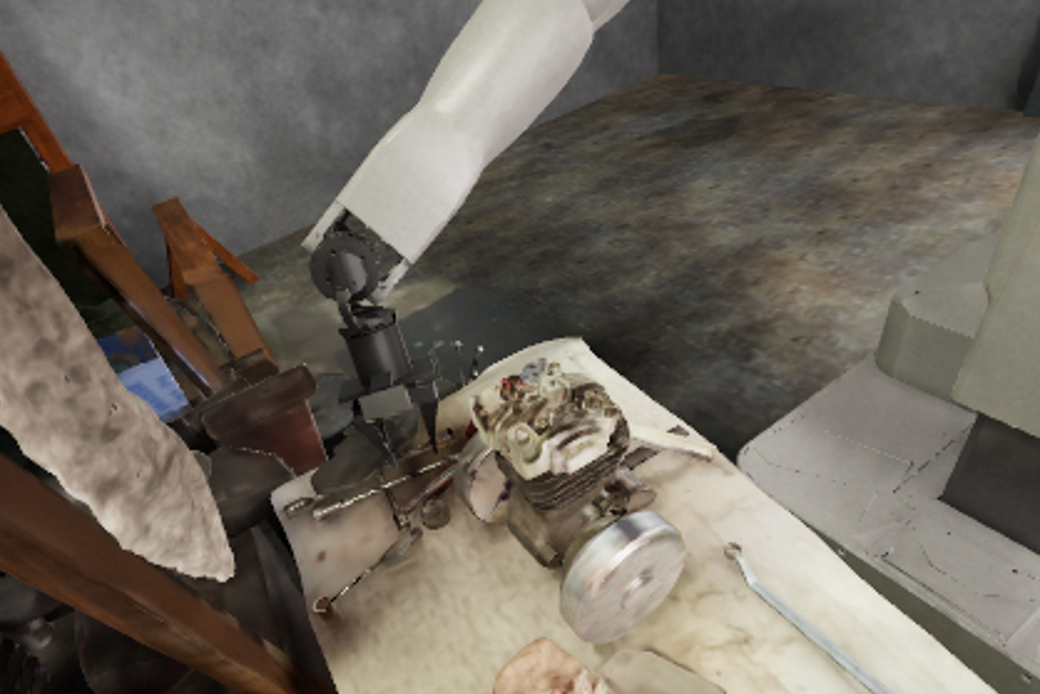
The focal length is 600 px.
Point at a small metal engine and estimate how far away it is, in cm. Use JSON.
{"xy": [635, 563], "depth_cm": 49.0}
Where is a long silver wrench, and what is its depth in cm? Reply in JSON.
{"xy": [772, 600], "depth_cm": 54.2}
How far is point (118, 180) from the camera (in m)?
1.95
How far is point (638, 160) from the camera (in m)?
2.19
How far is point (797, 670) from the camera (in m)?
0.50
